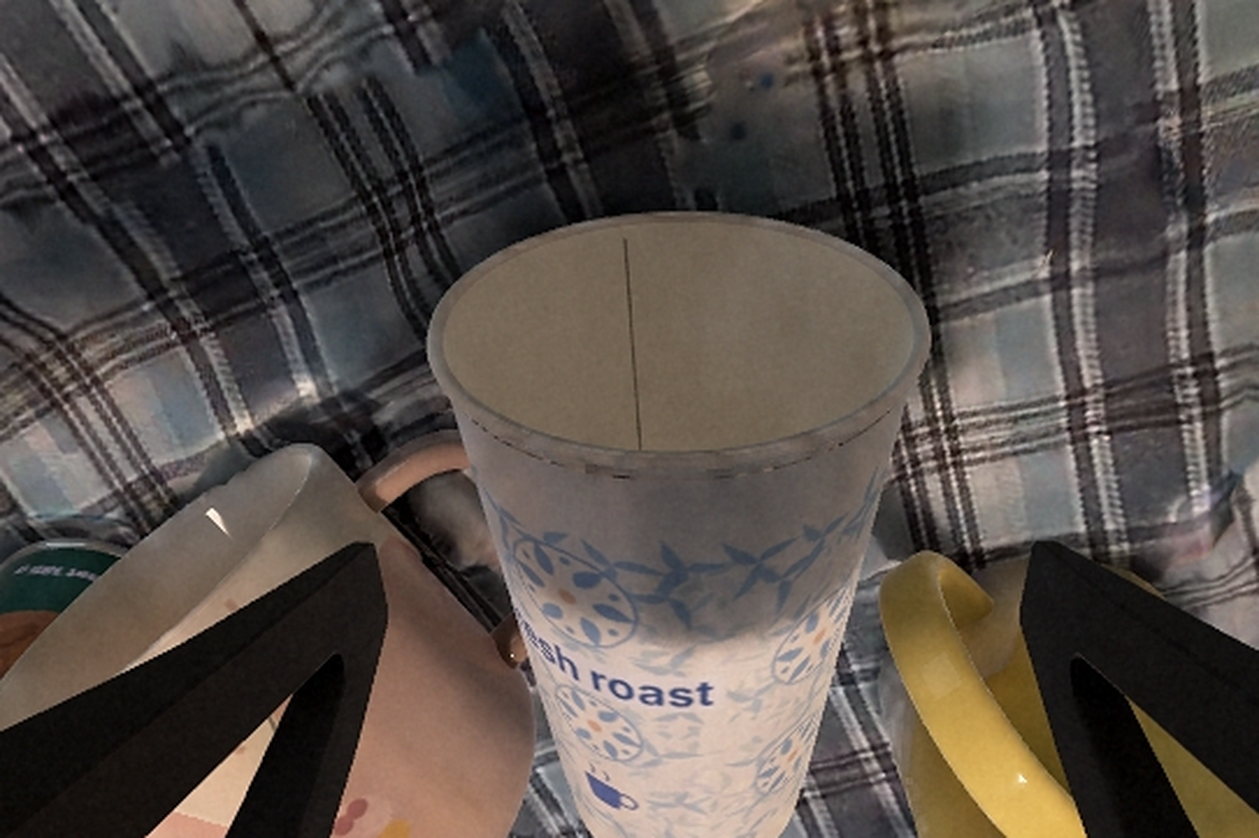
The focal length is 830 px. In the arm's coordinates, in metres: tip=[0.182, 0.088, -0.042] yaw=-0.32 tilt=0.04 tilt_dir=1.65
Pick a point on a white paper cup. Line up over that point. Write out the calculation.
White paper cup: at (653, 391)
Going straight down, the gripper lands at: (699, 537)
Offset right in the image: about -0.012 m
Offset up in the image: about -0.019 m (measured in the arm's xy plane; from this camera angle, the point appears above the landing spot)
Image right, in the arm's axes = (cos(yaw), sin(yaw)) = (cos(-0.32), sin(-0.32)) = (0.949, -0.315)
Image up, in the arm's axes = (-sin(yaw), cos(yaw)) = (0.315, 0.949)
Move = offset right * image right + offset up * image up = -0.012 * (0.949, -0.315) + (-0.019) * (0.315, 0.949) = (-0.017, -0.014) m
Goal = tip + move = (0.182, 0.088) + (-0.017, -0.014) = (0.165, 0.074) m
Length of the move = sqrt((-0.017)^2 + (-0.014)^2) = 0.022 m
Already lined up (within 0.02 m)? 0.022 >= 0.02, so no
